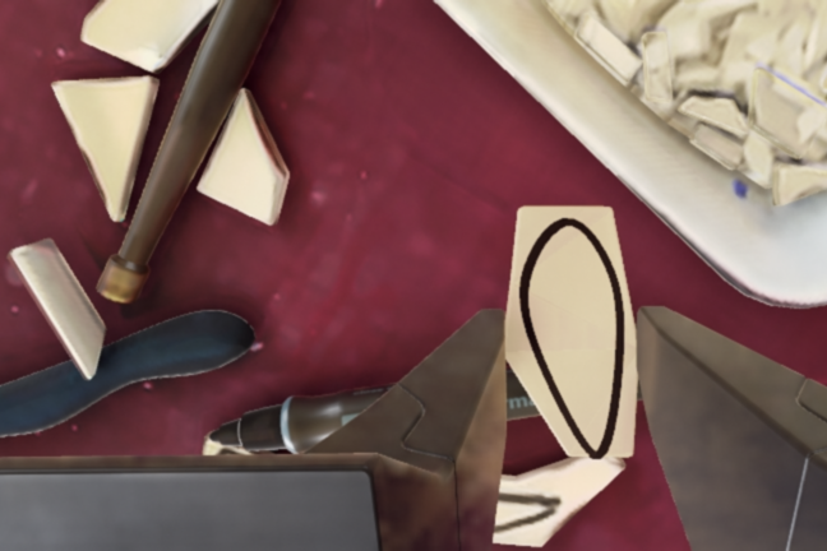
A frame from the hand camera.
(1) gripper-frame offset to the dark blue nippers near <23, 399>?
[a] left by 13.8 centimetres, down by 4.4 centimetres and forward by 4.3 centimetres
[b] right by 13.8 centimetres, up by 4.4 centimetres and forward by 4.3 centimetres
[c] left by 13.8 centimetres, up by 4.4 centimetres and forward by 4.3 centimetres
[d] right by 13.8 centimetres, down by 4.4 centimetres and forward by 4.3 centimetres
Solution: [a] left by 13.8 centimetres, down by 4.4 centimetres and forward by 4.3 centimetres
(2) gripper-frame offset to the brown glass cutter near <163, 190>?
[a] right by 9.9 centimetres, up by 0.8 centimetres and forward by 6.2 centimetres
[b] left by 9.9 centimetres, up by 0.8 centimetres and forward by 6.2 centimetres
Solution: [b] left by 9.9 centimetres, up by 0.8 centimetres and forward by 6.2 centimetres
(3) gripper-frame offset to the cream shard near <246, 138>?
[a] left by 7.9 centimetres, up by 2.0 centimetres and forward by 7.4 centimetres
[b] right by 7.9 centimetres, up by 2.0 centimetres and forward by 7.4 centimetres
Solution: [a] left by 7.9 centimetres, up by 2.0 centimetres and forward by 7.4 centimetres
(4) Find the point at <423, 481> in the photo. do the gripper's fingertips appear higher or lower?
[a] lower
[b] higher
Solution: [b] higher
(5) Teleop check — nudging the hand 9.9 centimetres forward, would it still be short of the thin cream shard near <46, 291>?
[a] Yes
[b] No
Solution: [b] No
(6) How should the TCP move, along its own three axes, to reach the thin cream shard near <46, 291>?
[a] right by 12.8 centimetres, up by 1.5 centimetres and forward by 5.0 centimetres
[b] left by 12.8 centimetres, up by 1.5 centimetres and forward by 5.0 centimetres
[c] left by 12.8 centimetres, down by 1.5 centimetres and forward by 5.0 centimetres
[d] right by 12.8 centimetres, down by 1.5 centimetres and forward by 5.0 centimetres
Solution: [c] left by 12.8 centimetres, down by 1.5 centimetres and forward by 5.0 centimetres
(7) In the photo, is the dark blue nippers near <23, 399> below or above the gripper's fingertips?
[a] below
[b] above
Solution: [a] below
